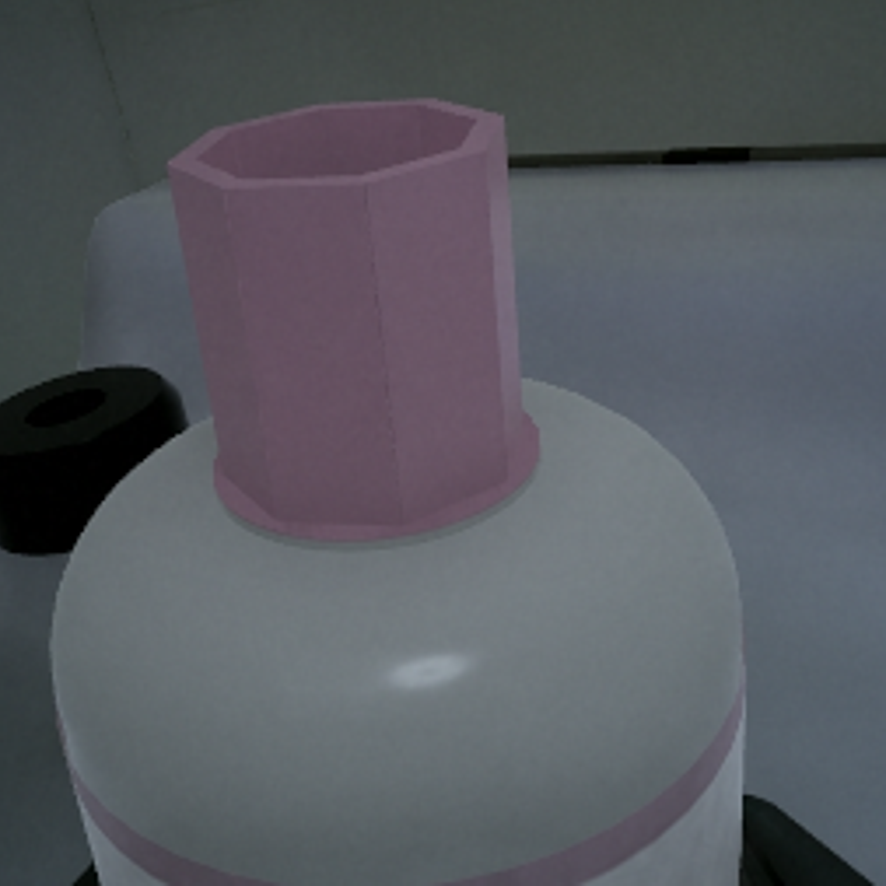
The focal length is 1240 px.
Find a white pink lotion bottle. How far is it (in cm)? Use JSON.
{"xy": [323, 548], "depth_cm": 6.7}
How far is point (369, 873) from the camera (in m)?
0.06
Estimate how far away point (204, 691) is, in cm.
6.3
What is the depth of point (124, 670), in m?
0.07
